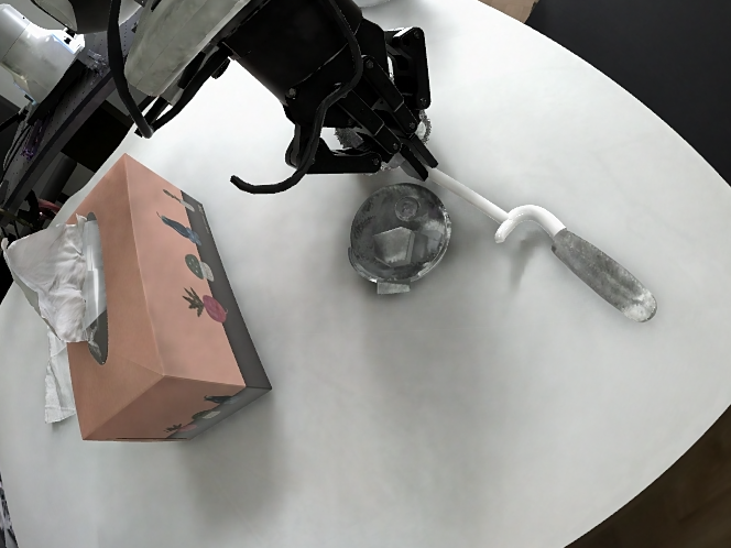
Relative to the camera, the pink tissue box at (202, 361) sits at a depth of 24.1 cm.
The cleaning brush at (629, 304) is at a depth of 20.8 cm.
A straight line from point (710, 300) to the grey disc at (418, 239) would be 24.0 cm long.
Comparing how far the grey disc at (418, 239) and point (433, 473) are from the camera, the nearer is point (433, 473).
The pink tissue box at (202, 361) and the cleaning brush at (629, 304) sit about 29.0 cm from each other.
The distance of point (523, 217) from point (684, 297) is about 14.2 cm.
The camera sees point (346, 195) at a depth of 34.0 cm.
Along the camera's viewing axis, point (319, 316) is 31.2 cm out.
